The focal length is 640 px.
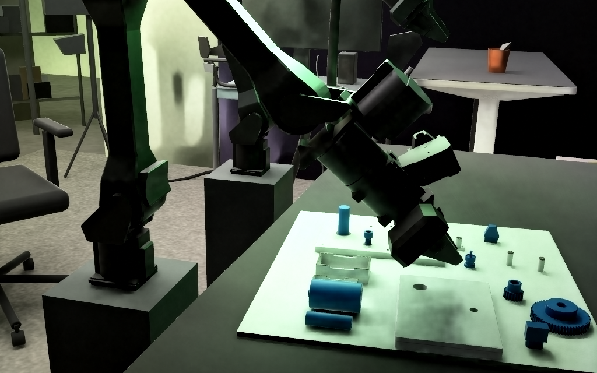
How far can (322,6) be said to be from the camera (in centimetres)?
232.5

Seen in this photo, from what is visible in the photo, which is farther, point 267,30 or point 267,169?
point 267,30

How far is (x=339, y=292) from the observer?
712 mm

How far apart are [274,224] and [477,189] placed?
1.371 feet

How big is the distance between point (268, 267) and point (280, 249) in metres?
0.047

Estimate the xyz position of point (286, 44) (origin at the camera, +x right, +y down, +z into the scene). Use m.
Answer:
(-0.045, -0.532, 2.398)

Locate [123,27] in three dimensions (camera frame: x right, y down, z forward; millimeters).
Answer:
(-189, -173, 696)

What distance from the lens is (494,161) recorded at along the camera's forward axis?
4.497 feet

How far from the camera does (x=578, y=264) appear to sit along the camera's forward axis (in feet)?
2.882

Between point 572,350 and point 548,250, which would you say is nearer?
point 572,350

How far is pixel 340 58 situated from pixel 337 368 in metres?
1.822

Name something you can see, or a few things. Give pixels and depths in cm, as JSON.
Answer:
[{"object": "large blue gear", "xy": [571, 315], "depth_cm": 69.6}, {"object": "small blue block", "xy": [540, 329], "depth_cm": 65.0}, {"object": "thick blue cylinder", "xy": [339, 299], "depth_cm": 71.0}, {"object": "chair", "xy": [40, 200], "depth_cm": 224.6}, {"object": "table", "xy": [471, 74], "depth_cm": 243.7}, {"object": "thin blue cylinder", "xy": [312, 316], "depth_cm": 68.8}]

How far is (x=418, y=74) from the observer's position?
240.7cm

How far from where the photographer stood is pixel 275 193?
1210mm

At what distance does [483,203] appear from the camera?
1.111 m

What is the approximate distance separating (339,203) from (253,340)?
45.6 centimetres

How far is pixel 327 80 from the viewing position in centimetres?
146.1
